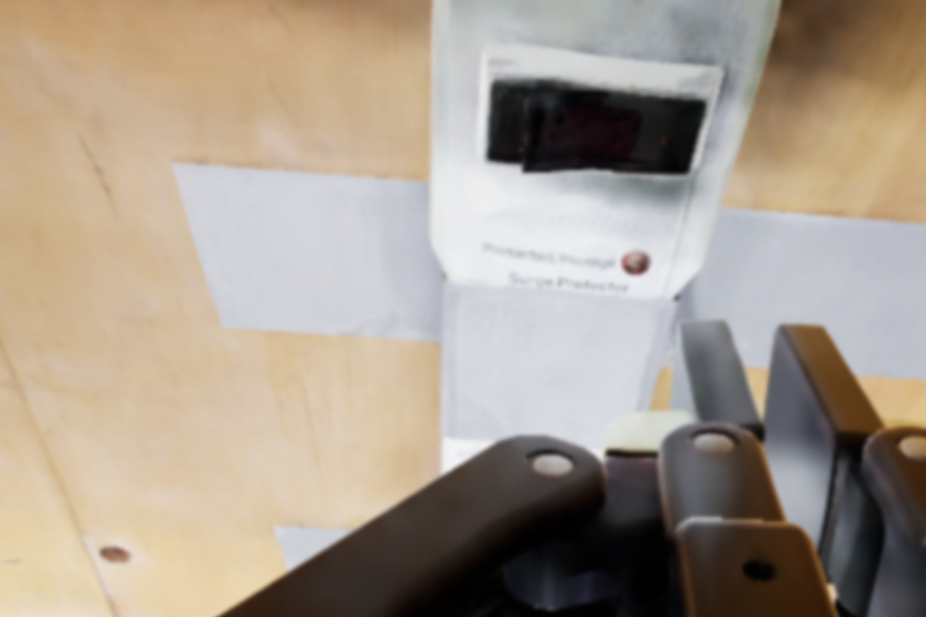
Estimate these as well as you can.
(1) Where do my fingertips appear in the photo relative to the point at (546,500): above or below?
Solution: Above.
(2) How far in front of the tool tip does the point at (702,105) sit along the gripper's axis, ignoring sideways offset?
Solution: 16 mm.
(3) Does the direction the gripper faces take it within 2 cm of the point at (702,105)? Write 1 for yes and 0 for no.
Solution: 0
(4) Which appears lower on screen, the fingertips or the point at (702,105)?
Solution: The fingertips.
